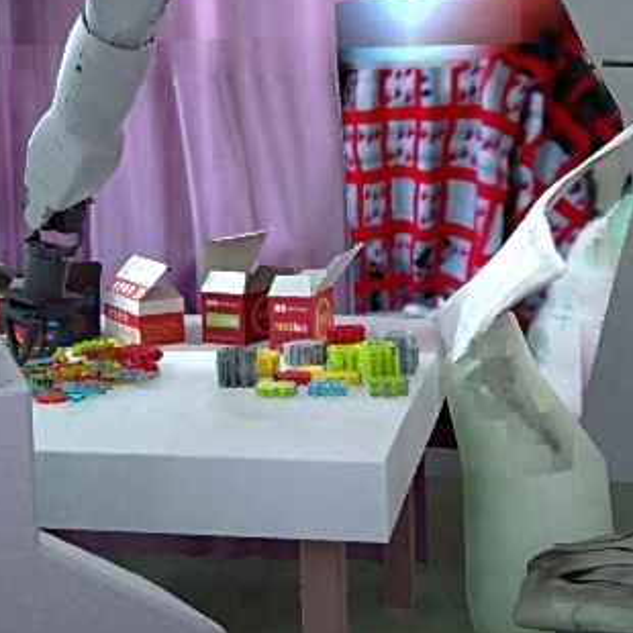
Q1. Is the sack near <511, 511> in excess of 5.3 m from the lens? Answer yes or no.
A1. No.

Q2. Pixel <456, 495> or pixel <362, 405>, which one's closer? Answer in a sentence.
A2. Looking at pixel <362, 405> and pixel <456, 495>, the camera sits closer to pixel <362, 405>.

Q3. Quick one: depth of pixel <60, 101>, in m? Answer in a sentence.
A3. From where the picture was taken, pixel <60, 101> is about 2.05 m away.

